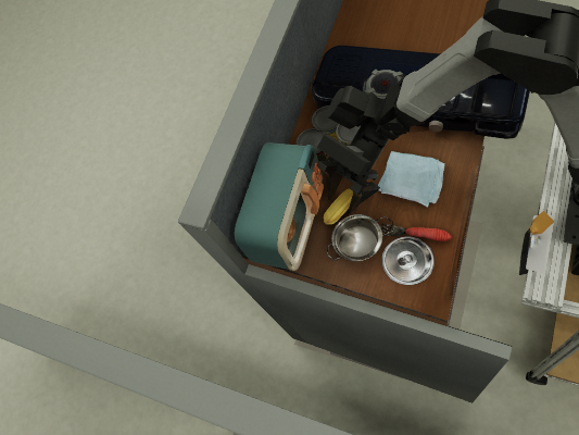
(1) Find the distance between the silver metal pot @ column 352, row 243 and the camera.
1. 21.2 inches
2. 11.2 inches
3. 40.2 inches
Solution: 3
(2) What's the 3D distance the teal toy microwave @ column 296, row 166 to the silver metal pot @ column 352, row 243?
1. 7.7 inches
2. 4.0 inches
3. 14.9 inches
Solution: 1
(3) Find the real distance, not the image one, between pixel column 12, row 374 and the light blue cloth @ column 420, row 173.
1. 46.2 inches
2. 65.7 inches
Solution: 2
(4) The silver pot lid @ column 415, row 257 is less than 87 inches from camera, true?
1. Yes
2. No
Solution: 1
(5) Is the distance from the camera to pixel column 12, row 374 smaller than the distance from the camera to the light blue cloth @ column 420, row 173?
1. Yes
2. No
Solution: 2
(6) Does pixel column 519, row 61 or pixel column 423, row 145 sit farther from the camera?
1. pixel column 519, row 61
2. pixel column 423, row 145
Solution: 2
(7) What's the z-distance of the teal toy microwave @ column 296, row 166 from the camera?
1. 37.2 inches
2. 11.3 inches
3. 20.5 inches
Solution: 1
